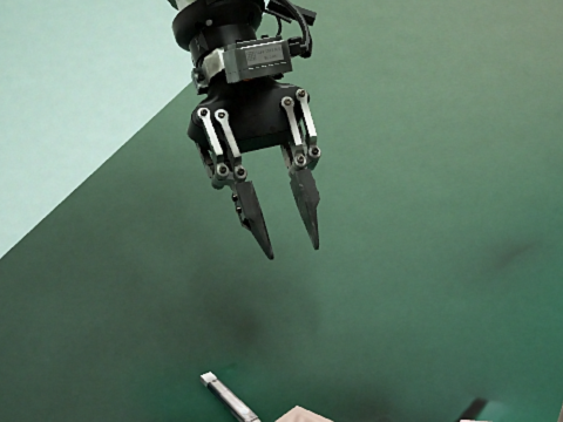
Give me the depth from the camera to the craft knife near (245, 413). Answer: About 173 cm
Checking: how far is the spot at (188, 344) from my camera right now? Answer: About 182 cm
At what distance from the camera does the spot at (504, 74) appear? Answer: About 222 cm
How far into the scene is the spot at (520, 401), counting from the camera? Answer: About 175 cm
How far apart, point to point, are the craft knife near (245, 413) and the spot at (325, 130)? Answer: About 45 cm
